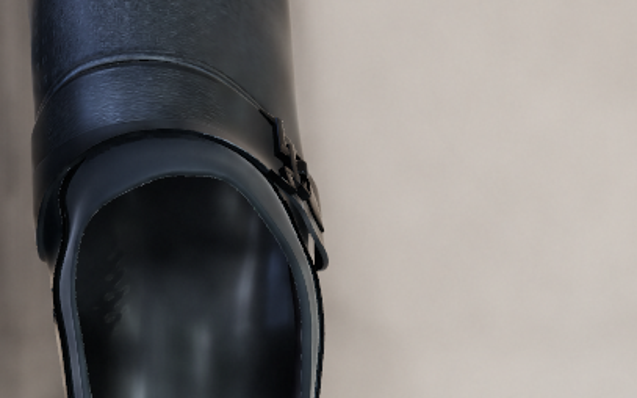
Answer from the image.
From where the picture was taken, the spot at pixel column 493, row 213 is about 31 centimeters away.
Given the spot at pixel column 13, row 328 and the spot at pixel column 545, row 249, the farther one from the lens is the spot at pixel column 545, row 249.
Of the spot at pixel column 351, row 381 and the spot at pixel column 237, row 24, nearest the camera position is the spot at pixel column 237, row 24.
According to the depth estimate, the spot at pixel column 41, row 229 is 19 centimeters from the camera.
